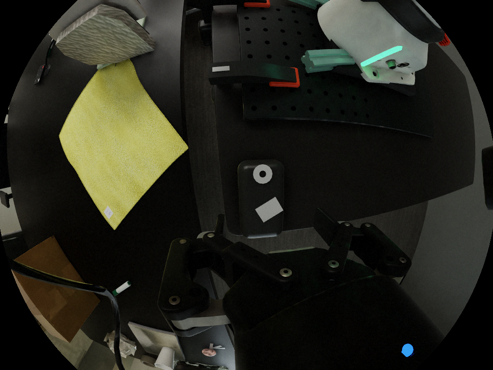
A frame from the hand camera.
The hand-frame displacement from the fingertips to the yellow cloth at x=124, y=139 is 287 millimeters left, 89 millimeters up and 196 millimeters forward.
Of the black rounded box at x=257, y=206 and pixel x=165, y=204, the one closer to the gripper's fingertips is the black rounded box at x=257, y=206.
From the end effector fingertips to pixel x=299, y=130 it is 124 millimeters.
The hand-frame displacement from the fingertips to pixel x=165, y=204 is 190 millimeters left, 60 millimeters down and 185 millimeters forward.
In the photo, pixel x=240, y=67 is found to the left of the gripper.
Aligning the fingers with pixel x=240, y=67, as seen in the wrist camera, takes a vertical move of 157 millimeters up.
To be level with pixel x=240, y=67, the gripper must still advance 33 millimeters.
